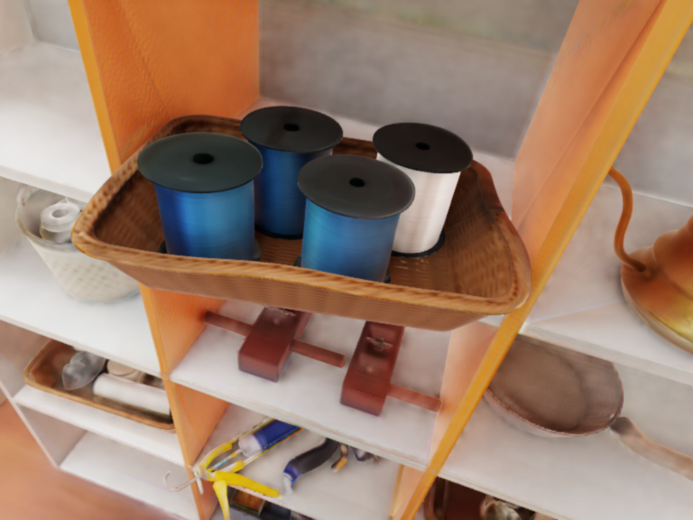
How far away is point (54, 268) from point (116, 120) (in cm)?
38.3

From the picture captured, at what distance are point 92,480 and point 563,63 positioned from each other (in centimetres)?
128.0

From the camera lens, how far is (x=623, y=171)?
611 millimetres

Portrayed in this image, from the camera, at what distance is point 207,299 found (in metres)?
0.73

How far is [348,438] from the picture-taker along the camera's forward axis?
0.63 metres

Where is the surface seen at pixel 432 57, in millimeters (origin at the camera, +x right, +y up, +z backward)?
(110, 259, -595)

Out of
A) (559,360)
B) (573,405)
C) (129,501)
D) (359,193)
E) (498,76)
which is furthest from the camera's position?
(129,501)

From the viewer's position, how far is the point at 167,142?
14.75 inches

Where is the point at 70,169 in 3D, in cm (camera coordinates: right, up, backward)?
(-30.1, 9.9, -50.7)

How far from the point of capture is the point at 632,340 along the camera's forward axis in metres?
0.41

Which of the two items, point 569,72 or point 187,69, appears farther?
point 187,69

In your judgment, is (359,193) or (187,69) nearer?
(359,193)

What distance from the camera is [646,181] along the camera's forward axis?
610 mm

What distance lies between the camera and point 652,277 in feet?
1.40

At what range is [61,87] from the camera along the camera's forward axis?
64.8 cm

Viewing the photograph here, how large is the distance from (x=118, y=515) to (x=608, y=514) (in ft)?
3.36

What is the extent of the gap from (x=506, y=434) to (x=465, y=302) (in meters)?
0.42
